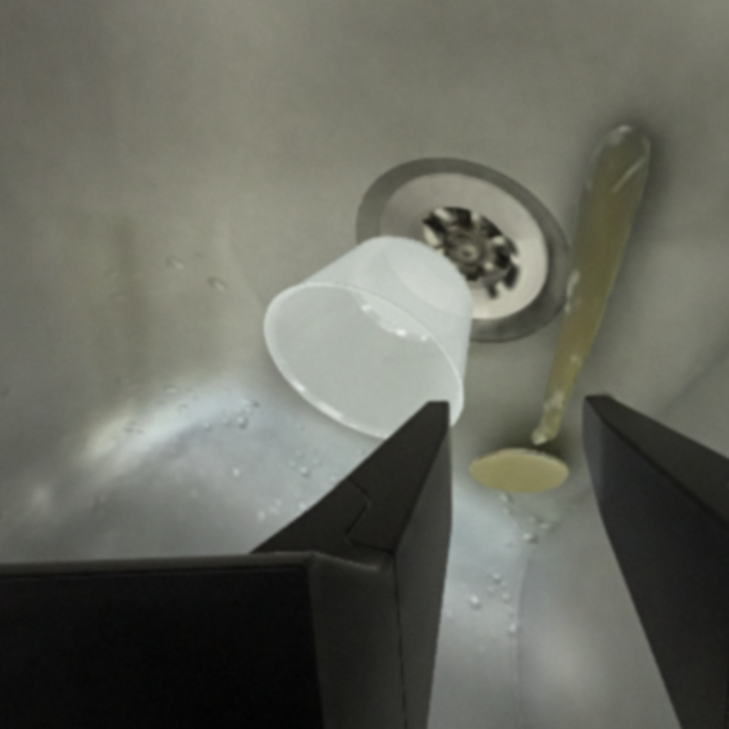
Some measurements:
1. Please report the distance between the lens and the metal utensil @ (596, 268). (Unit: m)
0.158 m.
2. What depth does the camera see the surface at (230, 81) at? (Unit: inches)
7.1 in.
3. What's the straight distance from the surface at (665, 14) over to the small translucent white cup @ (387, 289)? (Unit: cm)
10.0 cm.
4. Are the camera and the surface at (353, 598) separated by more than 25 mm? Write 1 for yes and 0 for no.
1
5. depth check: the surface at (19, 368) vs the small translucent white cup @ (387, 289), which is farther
The surface at (19, 368).
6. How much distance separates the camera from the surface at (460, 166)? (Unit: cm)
17.3 cm.
